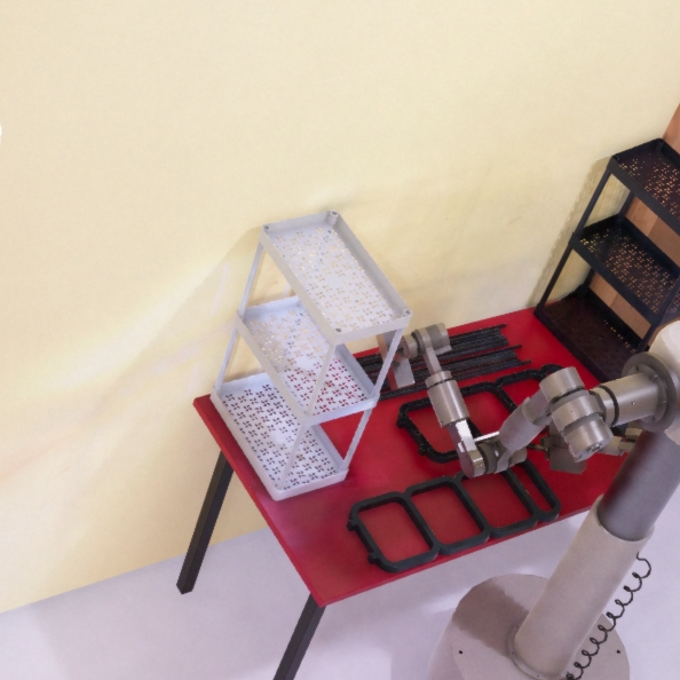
[request] Is the white tray shelf at (305, 301) nearer the camera than the black tray shelf at (642, 153), or is it the reverse?
a: the black tray shelf b: the white tray shelf
[reply] b
[request] Is the spot at (317, 214) nearer the camera than the spot at (583, 291), or is it the reverse?
a: the spot at (317, 214) b: the spot at (583, 291)
[reply] a
[request] Is the spot at (639, 361) nearer the camera than the spot at (465, 368), or is it the reverse?
a: the spot at (465, 368) b: the spot at (639, 361)
[reply] b
[request] Measure the black tray shelf at (642, 153) to the spot at (655, 447), straight line.
a: 1.65 meters b: 2.91 meters c: 0.94 meters d: 0.53 meters
[reply] c
[request] I'm wondering how far the spot at (465, 368) is from the white tray shelf at (305, 301).
a: 3.88 meters b: 1.88 meters c: 8.01 meters d: 0.91 meters
[reply] d
[request] Need depth of the spot at (655, 447) from the camera.
a: 6.26 meters b: 3.80 meters
[reply] b
